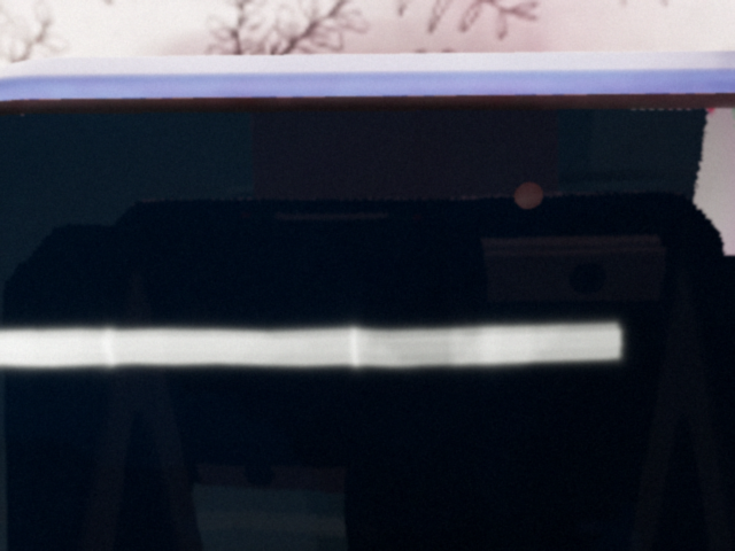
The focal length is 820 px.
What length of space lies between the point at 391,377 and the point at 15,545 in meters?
0.034

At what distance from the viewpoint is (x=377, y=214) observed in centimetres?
5.2

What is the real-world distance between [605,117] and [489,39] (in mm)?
68

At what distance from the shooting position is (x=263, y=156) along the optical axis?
0.165 feet

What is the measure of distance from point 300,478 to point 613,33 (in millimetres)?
81

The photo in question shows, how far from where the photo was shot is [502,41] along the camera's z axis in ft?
0.372

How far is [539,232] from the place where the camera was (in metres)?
0.052

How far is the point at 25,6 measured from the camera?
11.0 cm

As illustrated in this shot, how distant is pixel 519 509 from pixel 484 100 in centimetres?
3.2

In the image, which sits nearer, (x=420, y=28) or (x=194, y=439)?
(x=194, y=439)

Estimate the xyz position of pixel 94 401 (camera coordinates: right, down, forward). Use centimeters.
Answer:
(-2.0, 0.9, 5.9)

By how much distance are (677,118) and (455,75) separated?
0.013m

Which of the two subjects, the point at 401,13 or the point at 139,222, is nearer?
the point at 139,222

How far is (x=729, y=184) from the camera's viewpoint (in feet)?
0.166

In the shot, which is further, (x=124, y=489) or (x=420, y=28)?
(x=420, y=28)

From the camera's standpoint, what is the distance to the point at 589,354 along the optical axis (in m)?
0.056

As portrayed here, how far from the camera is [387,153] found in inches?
1.97

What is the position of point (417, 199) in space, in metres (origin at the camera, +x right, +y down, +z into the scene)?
(0.003, -0.005, 0.051)

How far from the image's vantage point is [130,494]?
0.207ft

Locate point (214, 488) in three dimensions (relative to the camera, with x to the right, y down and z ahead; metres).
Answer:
(-0.012, 0.016, 0.063)
